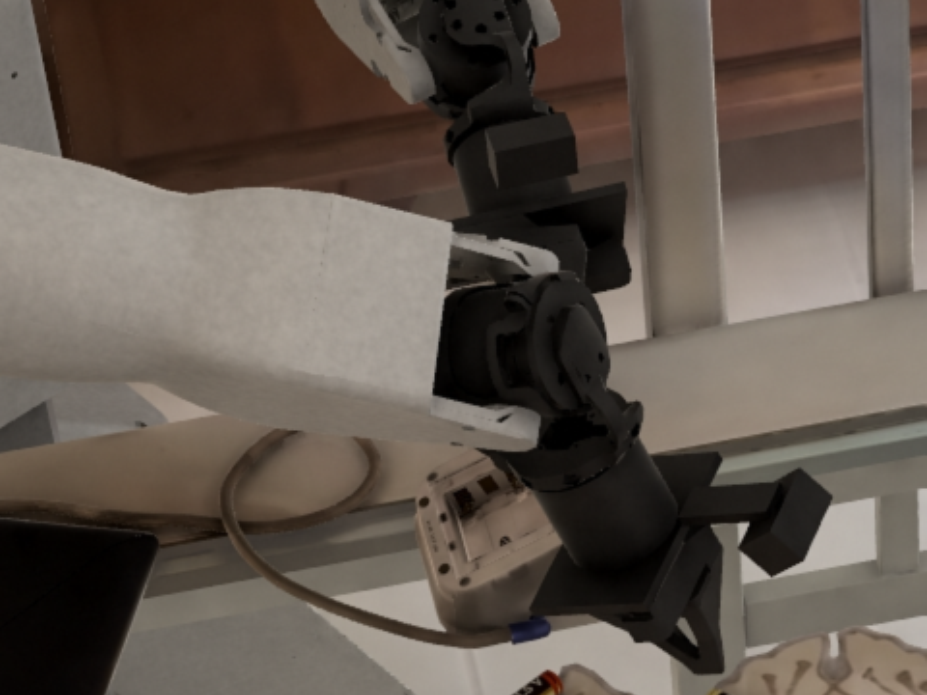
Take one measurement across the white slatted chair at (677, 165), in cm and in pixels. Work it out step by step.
Actual size ≈ 4.6 cm
Opposite edges: (633, 168), (718, 163)
Size in the image = √((718 − 633)² + (168 − 163)²) = 85 px
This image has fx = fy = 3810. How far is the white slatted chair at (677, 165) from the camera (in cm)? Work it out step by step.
Depth = focal length × actual size / size in the image = 3810 × 4.6 / 85 = 206.2 cm
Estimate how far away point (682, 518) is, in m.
1.795
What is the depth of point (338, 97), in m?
3.131
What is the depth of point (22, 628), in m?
1.995
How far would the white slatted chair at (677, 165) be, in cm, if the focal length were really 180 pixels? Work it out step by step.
Depth = focal length × actual size / size in the image = 180 × 4.6 / 85 = 9.7 cm
